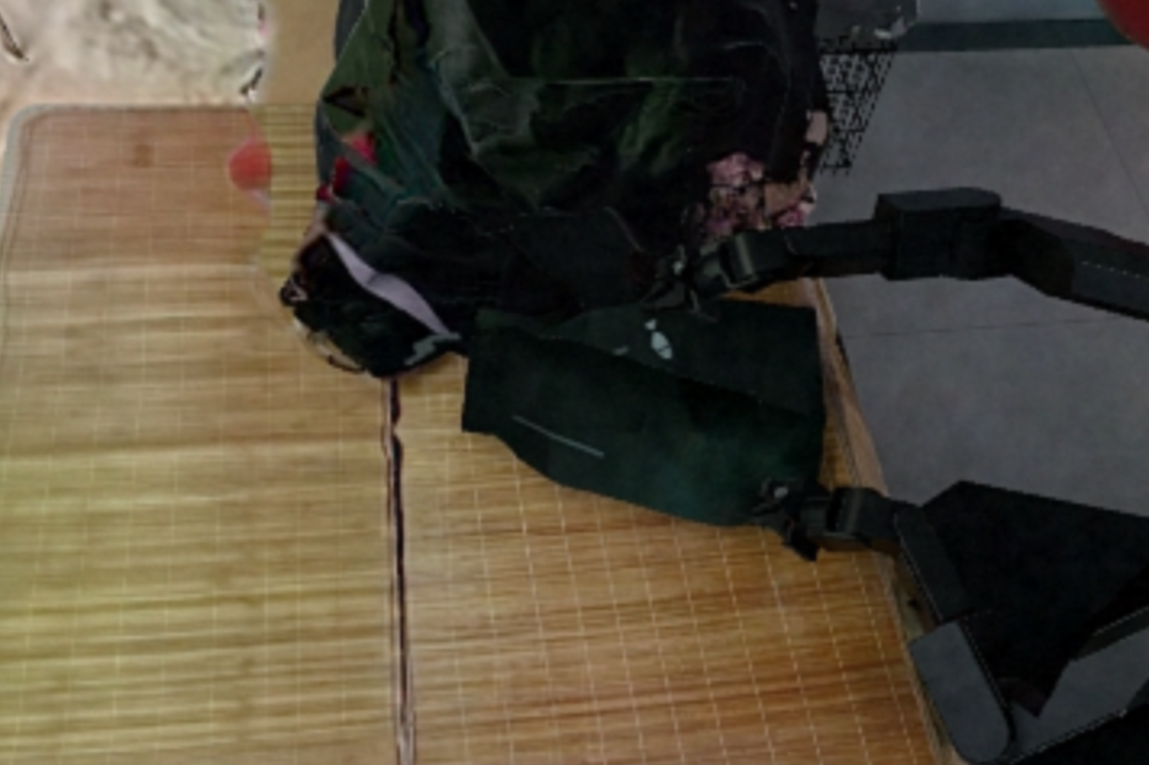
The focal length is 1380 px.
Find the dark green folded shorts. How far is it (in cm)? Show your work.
Pixel: (705, 418)
Opposite edges: (462, 411), (825, 411)
Apparent size = 825 − 462 = 363 px
Physical size ≈ 52.0 cm
Distance from the camera = focal length × physical size ÷ apparent size = 1380 × 52.0 ÷ 363 = 197.7 cm
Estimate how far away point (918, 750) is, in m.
1.79
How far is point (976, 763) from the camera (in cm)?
165.7
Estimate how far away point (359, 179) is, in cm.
200.5
